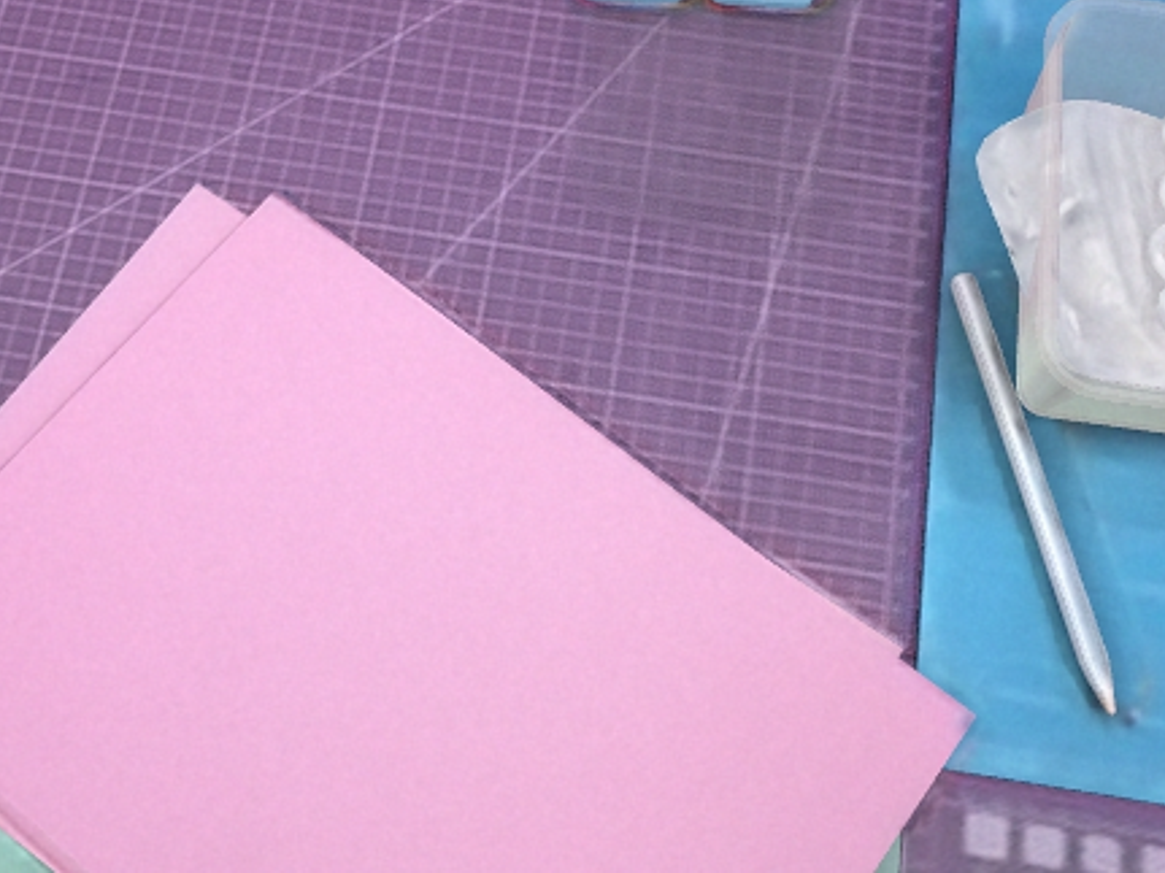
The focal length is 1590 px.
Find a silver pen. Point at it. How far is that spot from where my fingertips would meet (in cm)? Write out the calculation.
Where the fingertips would meet: at (614, 744), depth ≈ 9.9 cm
Silver pen: at (1042, 512), depth ≈ 53.0 cm
Forward = object depth − fingertip depth = 53.0 − 9.9 = 43.1 cm
Right of the fingertips ≈ 16.5 cm
Down from the fingertips ≈ 2.8 cm
Distance = √(forward² + right² + down²) = √(43.1² + 16.5² + 2.8²) = 46.2 cm
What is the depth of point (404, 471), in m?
0.538
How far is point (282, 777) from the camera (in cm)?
50.0
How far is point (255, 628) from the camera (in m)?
0.517
